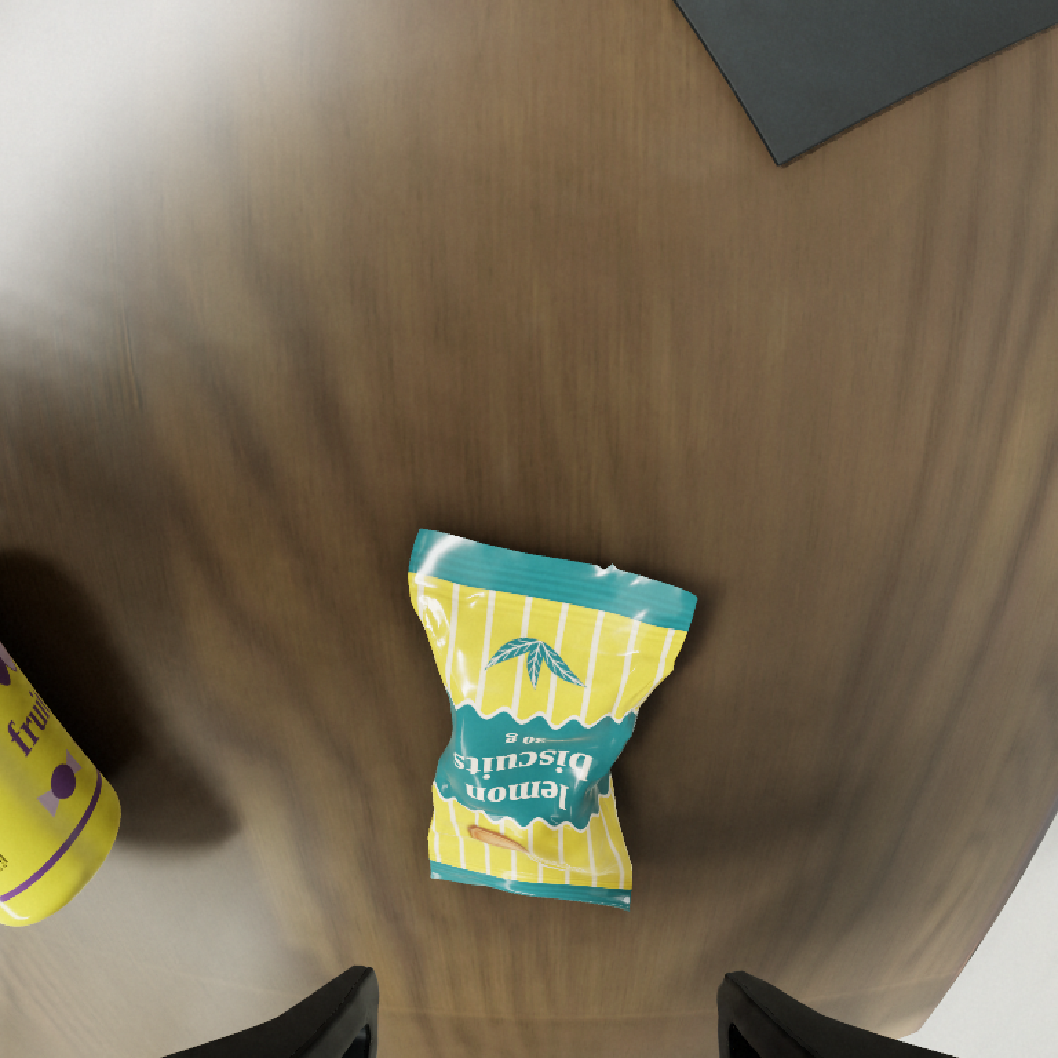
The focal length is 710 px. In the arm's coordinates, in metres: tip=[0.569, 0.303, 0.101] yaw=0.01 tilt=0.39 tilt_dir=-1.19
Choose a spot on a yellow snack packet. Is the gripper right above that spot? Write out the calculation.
Yellow snack packet: pixel (492, 615)
Going straight down, the gripper lands at: (520, 830)
Gap right in the picture ≈ -0.003 m
Gap up in the picture ≈ 0.058 m
Picture right, in the arm's axes = (cos(yaw), sin(yaw)) = (cos(0.01), sin(0.01)) = (1.000, 0.010)
Picture up, in the arm's axes = (-sin(yaw), cos(yaw)) = (-0.010, 1.000)
Move = gap right × picture right + gap up × picture up = -0.003 × (1.000, 0.010) + 0.058 × (-0.010, 1.000) = (-0.004, 0.058) m
Target = tip + move = (0.569, 0.303) + (-0.004, 0.058) = (0.565, 0.361) m
Length of the move = √((-0.004)² + 0.058²) = 0.058 m
Lined up (within 0.02 m)? 0.058 ≥ 0.02, so no
